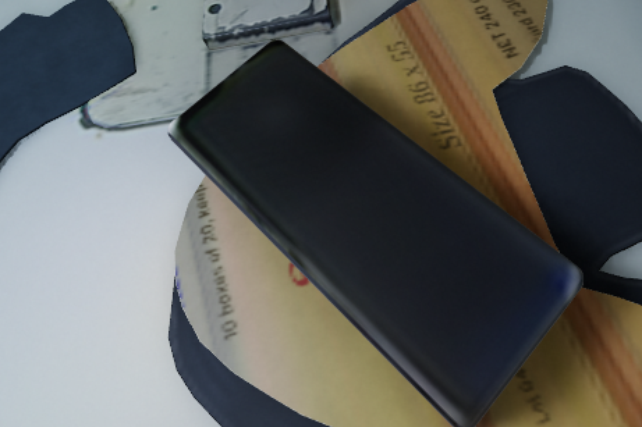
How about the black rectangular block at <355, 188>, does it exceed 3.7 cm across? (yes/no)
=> yes
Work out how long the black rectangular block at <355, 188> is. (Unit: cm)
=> 12.5 cm
